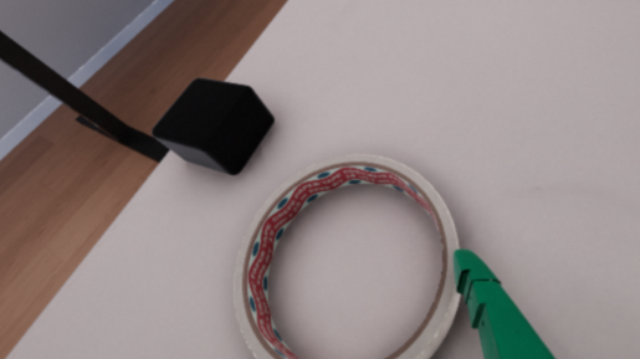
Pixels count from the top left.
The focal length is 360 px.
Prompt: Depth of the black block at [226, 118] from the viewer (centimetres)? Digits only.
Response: 18.6

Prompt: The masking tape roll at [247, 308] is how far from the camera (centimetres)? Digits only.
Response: 13.9

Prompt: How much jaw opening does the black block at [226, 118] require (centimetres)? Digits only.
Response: 5.3

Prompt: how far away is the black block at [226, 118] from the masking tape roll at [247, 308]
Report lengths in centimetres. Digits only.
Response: 9.3

